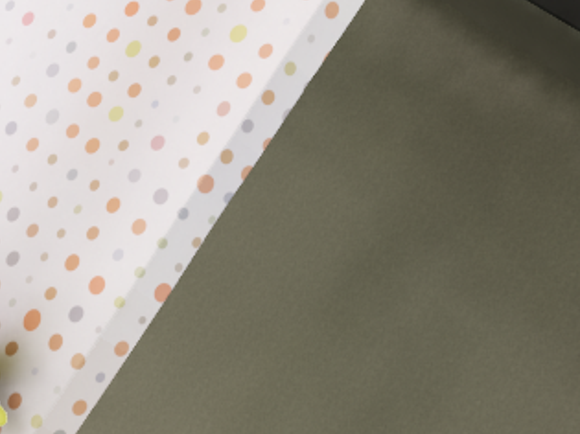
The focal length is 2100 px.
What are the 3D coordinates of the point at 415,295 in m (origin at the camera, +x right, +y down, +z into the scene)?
(0.105, 0.066, 1.767)

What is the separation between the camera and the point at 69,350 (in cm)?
89.5

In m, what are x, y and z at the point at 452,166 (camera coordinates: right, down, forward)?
(0.139, -0.043, 1.804)

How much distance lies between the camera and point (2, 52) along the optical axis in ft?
3.304

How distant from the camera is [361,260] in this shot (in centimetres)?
181.7

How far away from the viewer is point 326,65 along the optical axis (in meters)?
1.942

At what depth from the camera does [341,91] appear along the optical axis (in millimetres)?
1917

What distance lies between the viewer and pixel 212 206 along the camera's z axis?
903 millimetres

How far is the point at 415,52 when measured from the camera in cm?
188.6

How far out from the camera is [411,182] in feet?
5.978

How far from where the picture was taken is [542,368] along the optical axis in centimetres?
166.2

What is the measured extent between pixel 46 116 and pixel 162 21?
2.79 inches

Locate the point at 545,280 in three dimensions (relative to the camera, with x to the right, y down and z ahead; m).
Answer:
(0.206, 0.051, 1.697)
